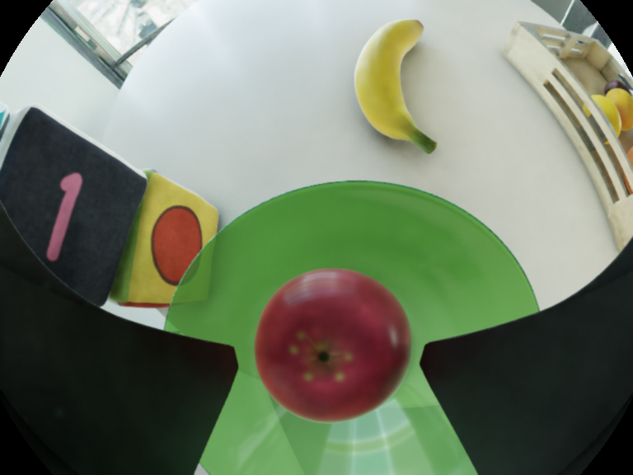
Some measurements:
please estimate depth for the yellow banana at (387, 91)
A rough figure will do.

approx. 0.14m

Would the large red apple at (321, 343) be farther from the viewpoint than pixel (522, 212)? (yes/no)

no

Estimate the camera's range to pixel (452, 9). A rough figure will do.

approx. 0.20m

